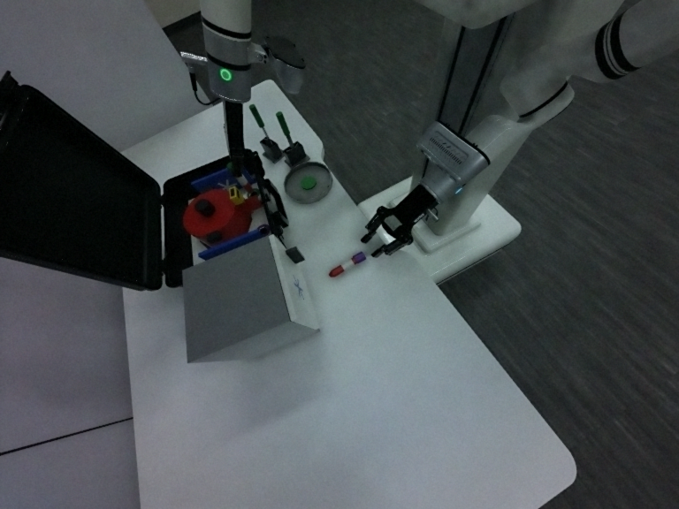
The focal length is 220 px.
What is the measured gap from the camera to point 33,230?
27.8cm

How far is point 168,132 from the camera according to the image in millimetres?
762

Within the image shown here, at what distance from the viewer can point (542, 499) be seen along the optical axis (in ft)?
0.961

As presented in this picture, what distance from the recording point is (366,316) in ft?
1.377

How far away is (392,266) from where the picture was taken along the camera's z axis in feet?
1.480

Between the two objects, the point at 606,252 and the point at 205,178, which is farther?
the point at 606,252

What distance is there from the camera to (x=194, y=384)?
41.8cm

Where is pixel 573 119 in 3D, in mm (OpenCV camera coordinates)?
(1506, -868, 1425)

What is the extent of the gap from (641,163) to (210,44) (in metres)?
2.100

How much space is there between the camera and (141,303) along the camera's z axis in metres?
0.507

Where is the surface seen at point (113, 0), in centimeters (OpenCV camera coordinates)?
(-55.3, -62.2, 54.1)

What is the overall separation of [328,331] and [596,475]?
3.954 ft

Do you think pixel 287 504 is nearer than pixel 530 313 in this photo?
Yes

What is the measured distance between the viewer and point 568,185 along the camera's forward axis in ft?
4.109

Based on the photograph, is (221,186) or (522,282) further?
(522,282)

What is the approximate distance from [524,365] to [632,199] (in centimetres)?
109.3

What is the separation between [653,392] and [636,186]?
103.0 centimetres
